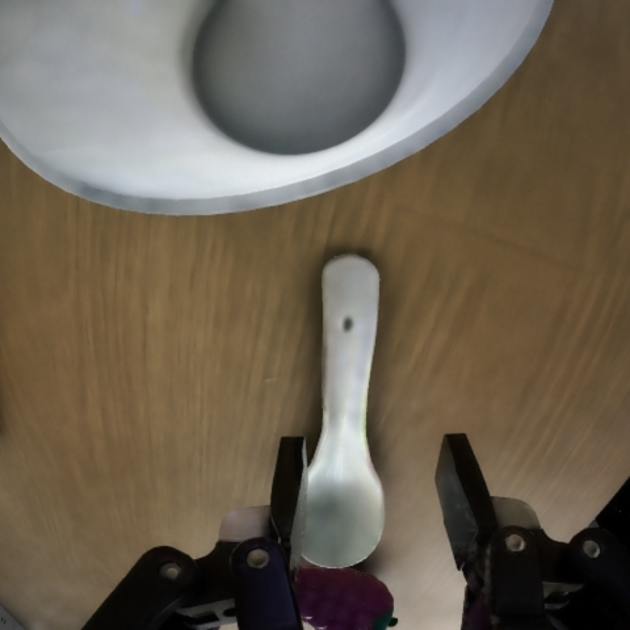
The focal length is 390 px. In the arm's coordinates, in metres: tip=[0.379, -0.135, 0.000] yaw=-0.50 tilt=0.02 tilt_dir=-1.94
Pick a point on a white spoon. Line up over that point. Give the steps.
White spoon: pixel (337, 534)
Where the gripper would land: (365, 392)
Gap right in the image ≈ -0.011 m
Gap up in the image ≈ -0.074 m
Image right, in the arm's axes = (cos(yaw), sin(yaw)) = (cos(-0.50), sin(-0.50)) = (0.878, -0.479)
Image up, in the arm's axes = (-sin(yaw), cos(yaw)) = (0.479, 0.878)
Move = gap right · image right + gap up · image up = -0.011 · (0.878, -0.479) + (-0.074) · (0.479, 0.878) = (-0.045, -0.060) m
New position = tip + move = (0.379, -0.135) + (-0.045, -0.060) = (0.334, -0.195) m
Length of the move = √((-0.045)² + (-0.060)²) = 0.075 m
Lined up before moving (within 0.02 m)? 0.075 ≥ 0.02, so no
